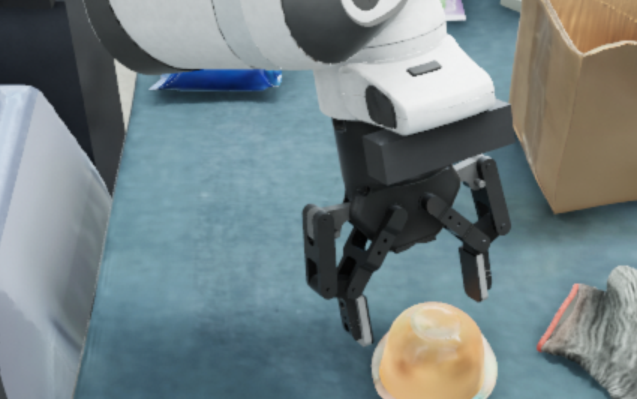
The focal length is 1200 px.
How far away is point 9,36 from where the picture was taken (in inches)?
49.75

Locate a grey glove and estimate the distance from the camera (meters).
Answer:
[619,323], 0.851 meters

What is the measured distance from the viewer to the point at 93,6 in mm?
695

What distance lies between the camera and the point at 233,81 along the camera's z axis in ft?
3.568

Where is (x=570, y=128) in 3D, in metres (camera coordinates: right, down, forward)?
(0.194, -0.055, 0.921)

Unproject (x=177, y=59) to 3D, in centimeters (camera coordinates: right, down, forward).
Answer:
(-8.1, -8.0, 69.8)

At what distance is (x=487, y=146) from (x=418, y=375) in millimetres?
179

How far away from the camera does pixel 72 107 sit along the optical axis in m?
1.320

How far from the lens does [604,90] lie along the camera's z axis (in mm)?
904

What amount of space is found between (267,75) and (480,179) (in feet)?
1.064

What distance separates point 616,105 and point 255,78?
33.3 centimetres

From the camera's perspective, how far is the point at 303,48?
0.643 m

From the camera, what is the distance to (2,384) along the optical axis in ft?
3.510

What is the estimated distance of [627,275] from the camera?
86.6 cm
